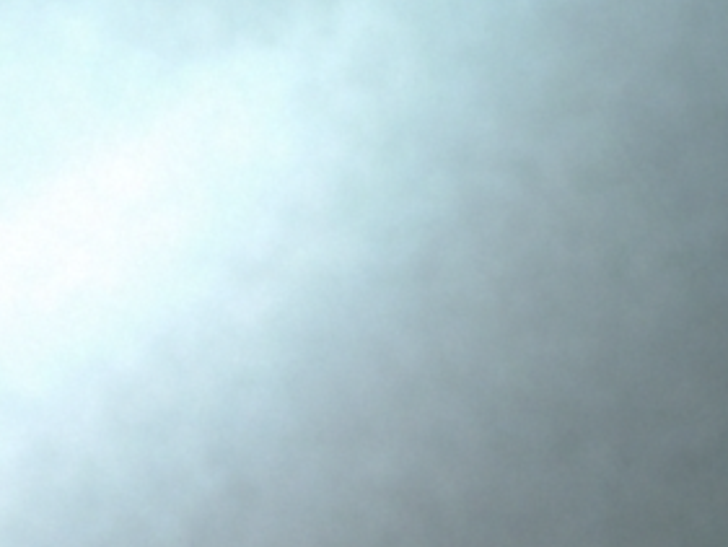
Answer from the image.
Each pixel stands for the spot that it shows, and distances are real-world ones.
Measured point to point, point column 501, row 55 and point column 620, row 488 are 44 mm apart.
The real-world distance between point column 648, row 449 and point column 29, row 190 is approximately 65 mm.
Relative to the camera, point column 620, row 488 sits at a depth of 208 mm.
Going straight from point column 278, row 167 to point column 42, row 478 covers 37 mm.
